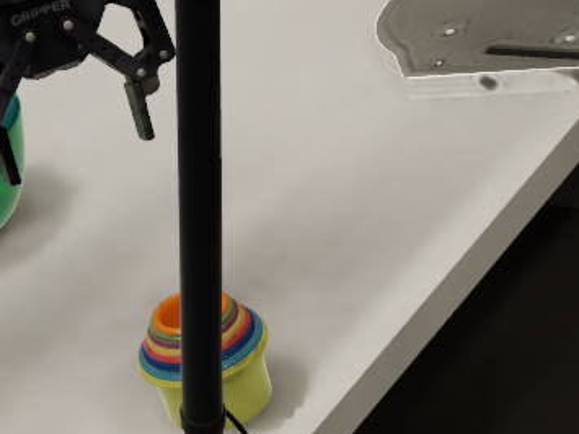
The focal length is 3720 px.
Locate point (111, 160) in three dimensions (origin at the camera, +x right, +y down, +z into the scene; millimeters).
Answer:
(-128, -41, 2678)

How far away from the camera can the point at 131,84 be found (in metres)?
2.34

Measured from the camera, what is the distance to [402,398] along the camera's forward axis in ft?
11.27

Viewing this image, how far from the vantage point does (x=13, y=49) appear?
2308 millimetres

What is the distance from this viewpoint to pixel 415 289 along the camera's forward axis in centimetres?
242.7

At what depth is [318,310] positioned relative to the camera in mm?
2436

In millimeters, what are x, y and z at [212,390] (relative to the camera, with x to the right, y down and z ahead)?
(-46, 104, 2224)

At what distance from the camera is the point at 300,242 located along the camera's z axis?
2.51 metres

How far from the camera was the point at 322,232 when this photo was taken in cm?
251.8

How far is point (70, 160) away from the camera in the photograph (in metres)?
2.69
